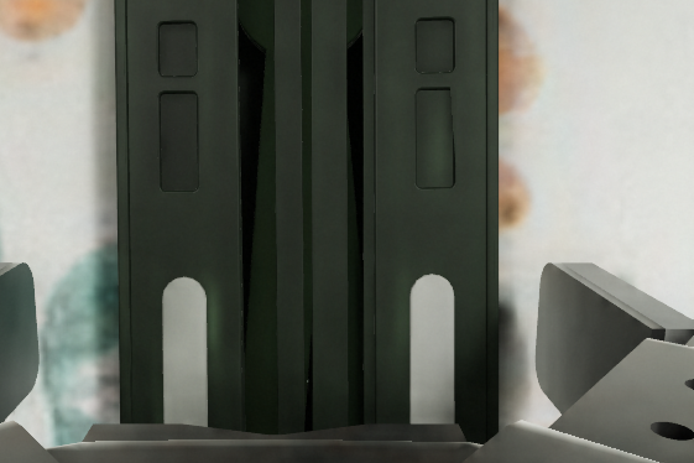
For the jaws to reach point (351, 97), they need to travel 1 centimeter to the right, 4 centimeters up and 1 centimeter forward.
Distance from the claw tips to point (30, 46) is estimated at 7 centimeters.
